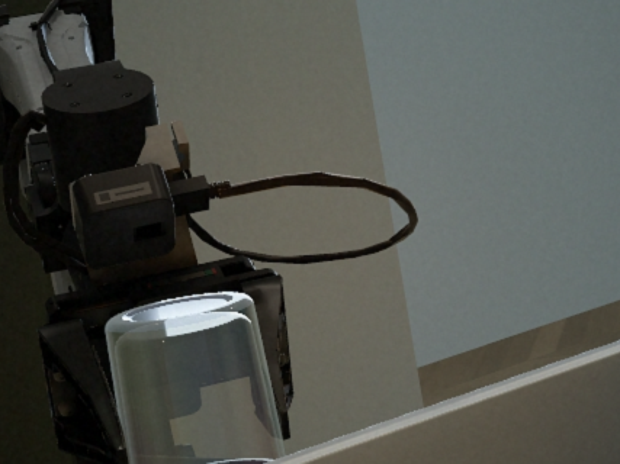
Does the camera see point x=89, y=7 at a greater distance than point x=143, y=193? Yes.
I want to know how far point x=58, y=99 is from the camera. In cm, please. Reply in plain English. As far as I can tell, point x=58, y=99 is 85.0 centimeters from the camera.
Looking at this photo, what's the depth of point x=230, y=187? In cm, please. Reply in plain English. From the lens, point x=230, y=187 is about 78.8 centimeters away.
Find the distance between point x=70, y=384 and the camera. In cm, please. Reply in plain English. As far as I can tell, point x=70, y=384 is 76.9 centimeters from the camera.
What's the camera's distance to point x=150, y=258? In cm, please. Reply in plain English. The camera sees point x=150, y=258 at a depth of 81.8 centimeters.
What's the distance to point x=74, y=247 from the camera position? In cm, please. Reply in plain English. Relative to the camera, point x=74, y=247 sits at a depth of 88.8 centimeters.
distance point x=230, y=187 and point x=58, y=99
In cm, please. Reply in plain English. A string stretched from point x=230, y=187 to point x=58, y=99 would measure 11.7 centimeters.
